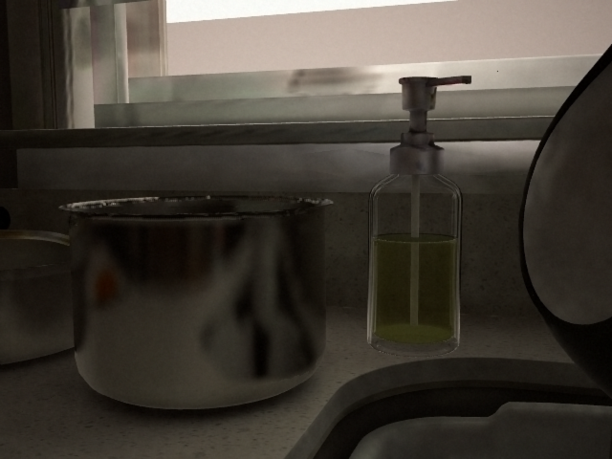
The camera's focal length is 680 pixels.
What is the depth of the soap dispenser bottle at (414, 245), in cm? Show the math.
True size ≈ 12.5 cm
Edges: (414, 356), (415, 175)
Apparent size = sqrt((415 - 414)^2 + (356 - 175)^2) = 181 px
Distance = focal length * true size / apparent size = 680 * 12.5 / 181 = 47.0 cm
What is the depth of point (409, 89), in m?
0.473
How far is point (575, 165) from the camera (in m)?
0.162
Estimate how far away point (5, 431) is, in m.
0.351
